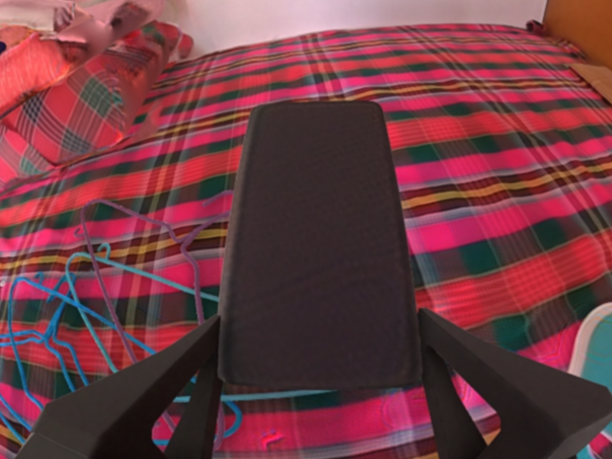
Operator: How far off is the point at <343, 112> from whoever took this picture?
Robot: approx. 155 mm
Operator: How far off is the light turquoise hanger at <263, 395> from whoever took this picture?
Robot: approx. 239 mm
Operator: How far off is the pink pillow at <59, 1> from whoever took this picture?
Robot: approx. 311 mm
Operator: How far off is the black phone at <296, 279> from whoever took this picture?
Robot: approx. 115 mm
Operator: How far off is the point at <157, 32> from whoever took this picture?
Robot: approx. 672 mm
Operator: How far off is the purple hanger at <182, 248> from whoever took this picture?
Robot: approx. 348 mm
